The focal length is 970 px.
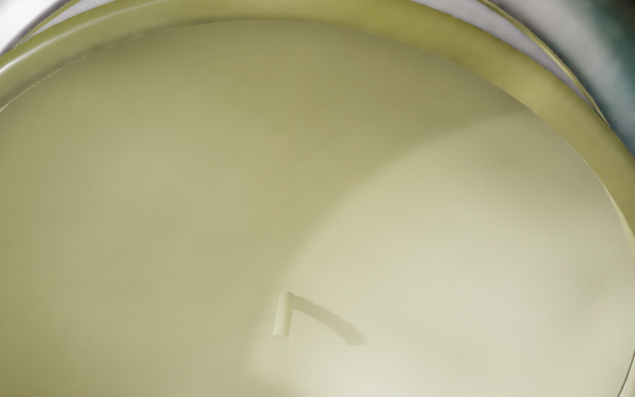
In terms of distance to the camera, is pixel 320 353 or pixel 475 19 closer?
pixel 475 19

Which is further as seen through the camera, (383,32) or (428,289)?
(428,289)

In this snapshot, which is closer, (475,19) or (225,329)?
(475,19)

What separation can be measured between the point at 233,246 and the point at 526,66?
3.3 cm

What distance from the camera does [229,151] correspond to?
0.080m

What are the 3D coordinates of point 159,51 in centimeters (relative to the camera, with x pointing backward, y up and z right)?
(-7.6, 1.2, -1.2)

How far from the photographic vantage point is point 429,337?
8.6 cm

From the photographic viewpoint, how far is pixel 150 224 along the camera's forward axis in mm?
82

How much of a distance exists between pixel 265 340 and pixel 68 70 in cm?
2.9

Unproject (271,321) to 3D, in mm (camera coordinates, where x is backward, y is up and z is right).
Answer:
(-86, -11, -4)

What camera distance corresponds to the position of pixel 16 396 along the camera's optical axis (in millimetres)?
88

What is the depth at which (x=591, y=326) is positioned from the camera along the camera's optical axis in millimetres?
84

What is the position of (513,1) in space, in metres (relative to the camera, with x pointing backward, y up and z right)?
(-0.074, 0.015, 0.015)

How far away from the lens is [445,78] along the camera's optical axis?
76mm

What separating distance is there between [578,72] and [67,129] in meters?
0.041

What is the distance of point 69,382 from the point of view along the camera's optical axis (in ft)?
0.289

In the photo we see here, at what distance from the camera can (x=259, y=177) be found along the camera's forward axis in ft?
0.264

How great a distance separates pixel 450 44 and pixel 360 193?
0.024 m

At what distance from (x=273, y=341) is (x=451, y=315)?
0.016 meters

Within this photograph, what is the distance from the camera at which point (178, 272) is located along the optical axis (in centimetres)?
8.4

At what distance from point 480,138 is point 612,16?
0.015m
